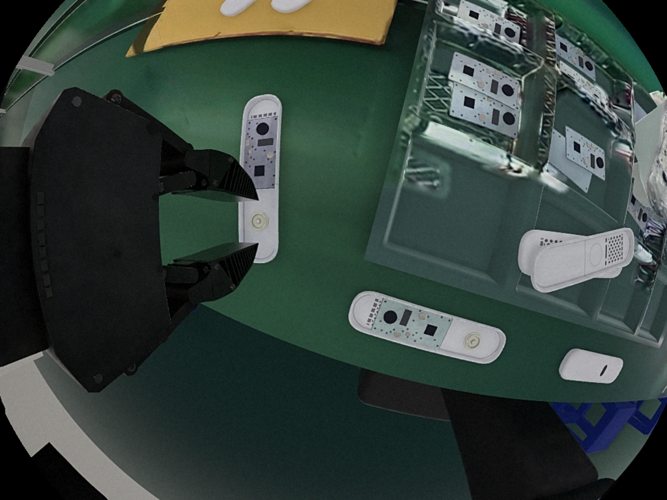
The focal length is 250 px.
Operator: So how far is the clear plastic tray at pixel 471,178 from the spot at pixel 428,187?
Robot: 3.9 cm.
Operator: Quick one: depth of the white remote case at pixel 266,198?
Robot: 20.9 cm.
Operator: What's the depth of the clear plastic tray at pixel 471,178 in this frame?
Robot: 17.9 cm.
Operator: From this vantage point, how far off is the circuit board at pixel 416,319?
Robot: 20.1 cm.
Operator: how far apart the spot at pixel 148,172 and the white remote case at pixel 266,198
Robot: 14.7 cm.
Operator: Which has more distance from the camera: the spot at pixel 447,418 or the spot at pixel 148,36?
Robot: The spot at pixel 447,418.
